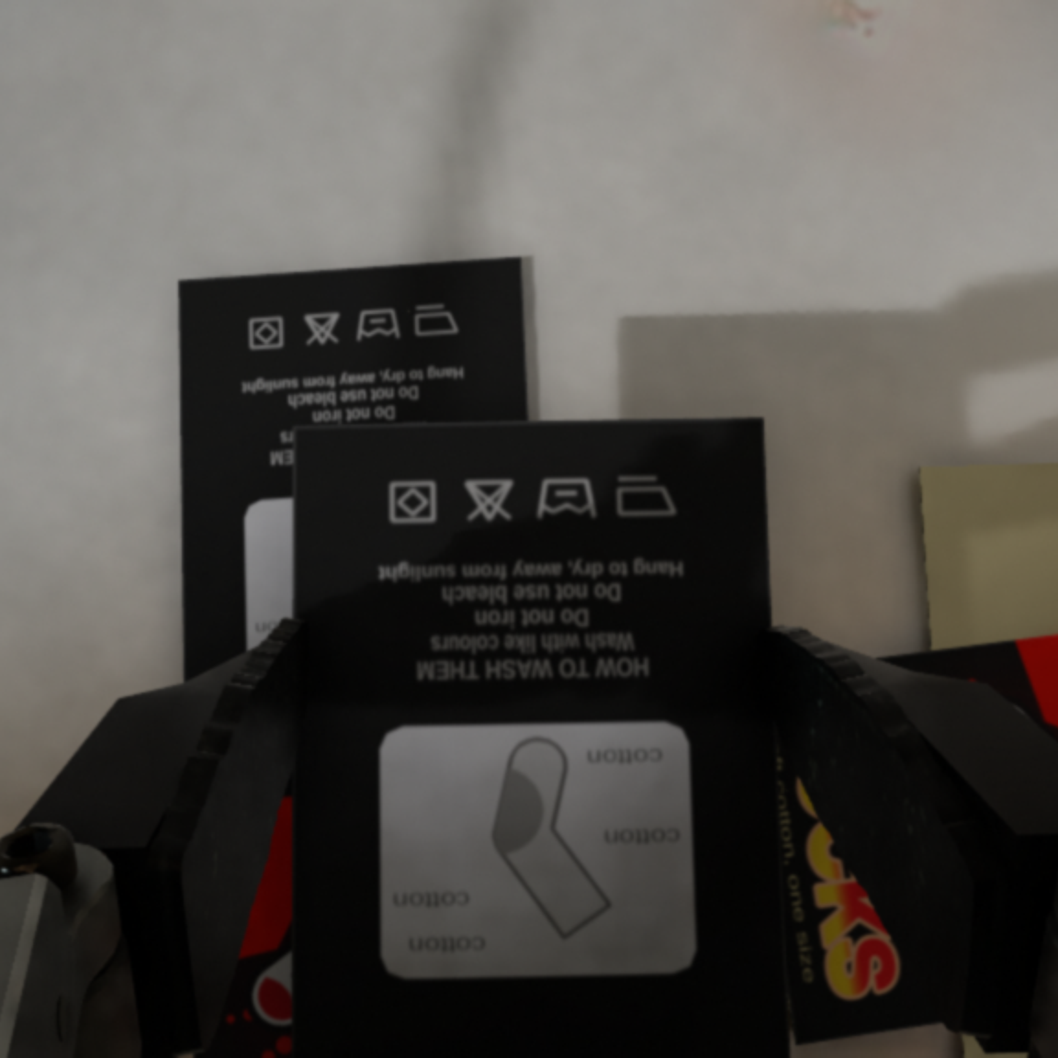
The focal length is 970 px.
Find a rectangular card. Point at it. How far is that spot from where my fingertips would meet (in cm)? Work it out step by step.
Where the fingertips would meet: pixel (531, 643), depth ≈ 13.4 cm
Rectangular card: pixel (1012, 544), depth ≈ 18.0 cm
Forward = object depth - fingertip depth = 18.0 - 13.4 = 4.6 cm
Right of the fingertips ≈ 9.3 cm
Down from the fingertips ≈ -1.3 cm
Total distance = √(forward² + right² + down²) = √(4.6² + 9.3² + (-1.3)²) = 10.5 cm
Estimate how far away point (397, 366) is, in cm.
18.3
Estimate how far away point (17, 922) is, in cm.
5.1
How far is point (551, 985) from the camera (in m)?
0.125
